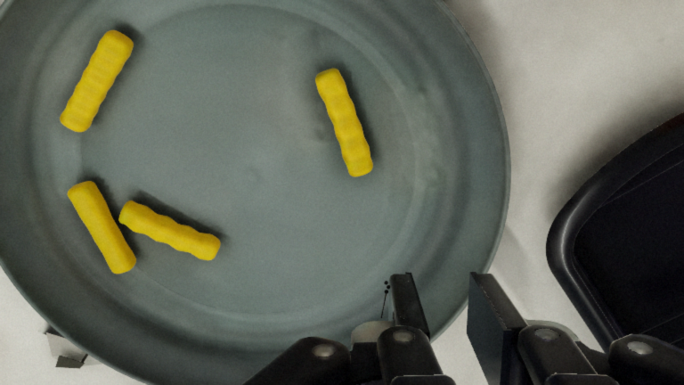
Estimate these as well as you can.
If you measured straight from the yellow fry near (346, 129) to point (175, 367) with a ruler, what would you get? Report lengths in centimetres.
16.9
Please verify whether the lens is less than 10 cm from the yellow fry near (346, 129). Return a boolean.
false
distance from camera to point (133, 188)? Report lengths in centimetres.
28.5
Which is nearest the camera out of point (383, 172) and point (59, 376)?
point (383, 172)
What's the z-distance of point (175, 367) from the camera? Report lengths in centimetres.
30.9
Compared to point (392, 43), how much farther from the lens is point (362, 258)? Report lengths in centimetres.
4.9
